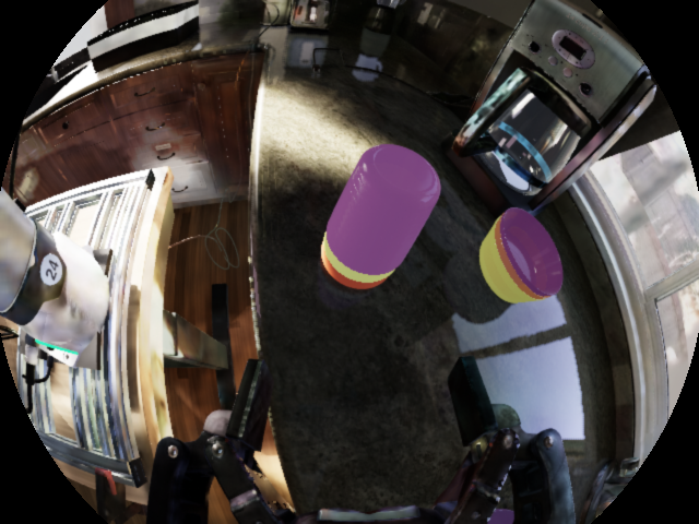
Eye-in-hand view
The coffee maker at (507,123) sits 0.359 meters from the gripper's fingertips.
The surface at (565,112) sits 0.371 meters from the gripper's fingertips.
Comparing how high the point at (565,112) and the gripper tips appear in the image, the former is higher.
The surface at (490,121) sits 0.309 meters from the gripper's fingertips.
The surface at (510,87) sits 0.325 meters from the gripper's fingertips.
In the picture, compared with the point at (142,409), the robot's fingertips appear higher.
